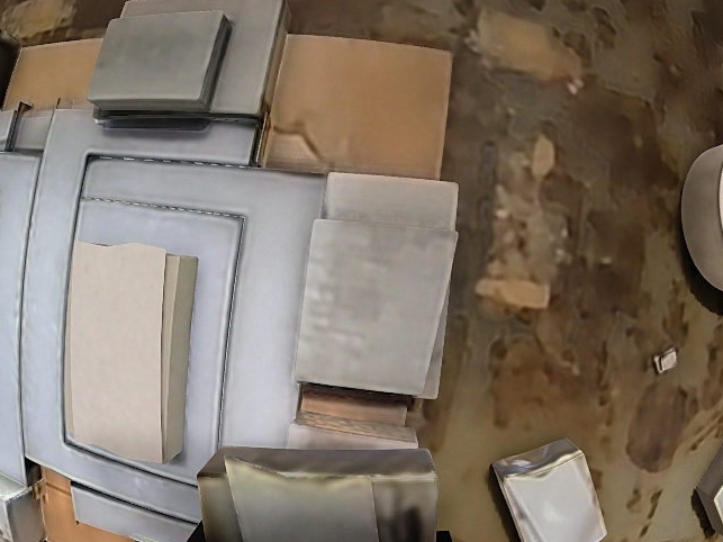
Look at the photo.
### Distance from camera: which is greater, the point at (119, 11) or the point at (50, 250)?
The point at (119, 11)

### What's the distance from my viewpoint to the white tape roll seen at (701, 204)? Use centimeters.
17cm

### From where this photo was taken, how far away is the point at (485, 388)? Use centimeters.
19cm

### Depth reading at the beige block seen at (177, 355)? Use centimeters.
16cm

